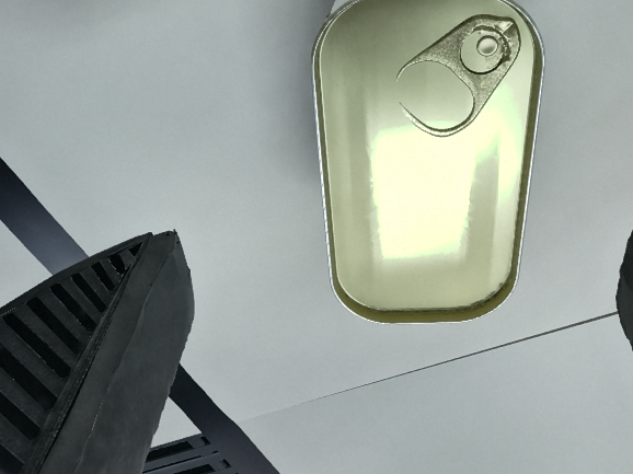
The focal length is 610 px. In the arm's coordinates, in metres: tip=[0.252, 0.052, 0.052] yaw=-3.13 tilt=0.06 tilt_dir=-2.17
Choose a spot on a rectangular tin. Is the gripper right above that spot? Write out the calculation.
Rectangular tin: pixel (413, 50)
Spot straight below the gripper: (402, 178)
Error right in the picture ≈ 0.002 m
Error up in the picture ≈ 0.035 m
Picture right, in the arm's axes = (cos(yaw), sin(yaw)) = (cos(-3.13), sin(-3.13)) = (-1.000, -0.012)
Picture up, in the arm's axes = (-sin(yaw), cos(yaw)) = (0.012, -1.000)
Move = error right × picture right + error up × picture up = 0.002 × (-1.000, -0.012) + 0.035 × (0.012, -1.000) = (-0.002, -0.035) m
New position = tip + move = (0.252, 0.052) + (-0.002, -0.035) = (0.250, 0.017) m
Length of the move = √((-0.002)² + (-0.035)²) = 0.035 m
Lined up (within 0.02 m)? 0.035 ≥ 0.02, so no
